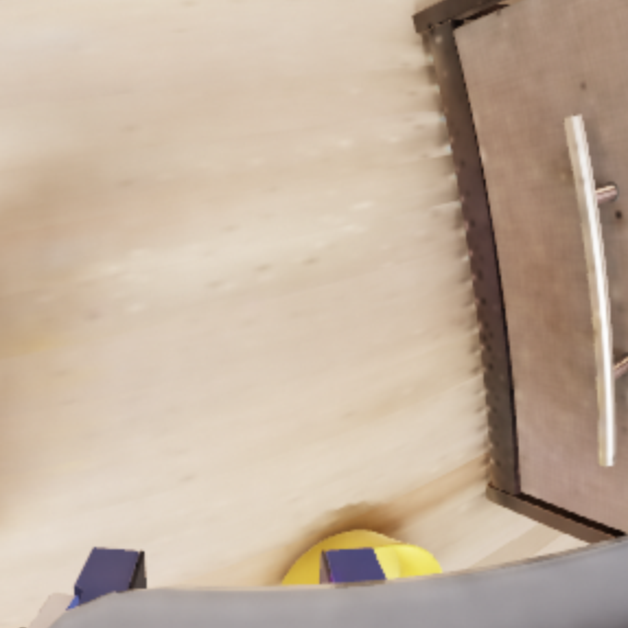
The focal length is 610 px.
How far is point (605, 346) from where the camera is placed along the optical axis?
30.4 centimetres

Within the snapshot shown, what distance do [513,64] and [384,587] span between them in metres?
0.351

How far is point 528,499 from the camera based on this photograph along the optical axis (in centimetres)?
43.3

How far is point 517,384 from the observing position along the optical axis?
0.415 m

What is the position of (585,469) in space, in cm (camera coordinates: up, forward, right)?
(-10.9, 37.3, 17.9)

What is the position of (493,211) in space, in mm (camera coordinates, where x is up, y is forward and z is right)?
(64, 391, 120)

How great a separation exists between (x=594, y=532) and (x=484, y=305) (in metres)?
0.181

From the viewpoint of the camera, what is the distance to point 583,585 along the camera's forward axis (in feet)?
0.170

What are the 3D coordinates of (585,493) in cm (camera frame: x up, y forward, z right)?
(-12.7, 37.7, 18.2)

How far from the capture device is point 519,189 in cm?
36.4

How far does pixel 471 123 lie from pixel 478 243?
0.272 ft

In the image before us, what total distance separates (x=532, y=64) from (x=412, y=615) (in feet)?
1.121

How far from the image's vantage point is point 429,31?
38.8 centimetres

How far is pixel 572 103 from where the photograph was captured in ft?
1.009

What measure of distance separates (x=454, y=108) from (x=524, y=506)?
29.6 centimetres

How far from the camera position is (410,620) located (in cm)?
5.0

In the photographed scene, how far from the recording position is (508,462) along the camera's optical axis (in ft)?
1.448
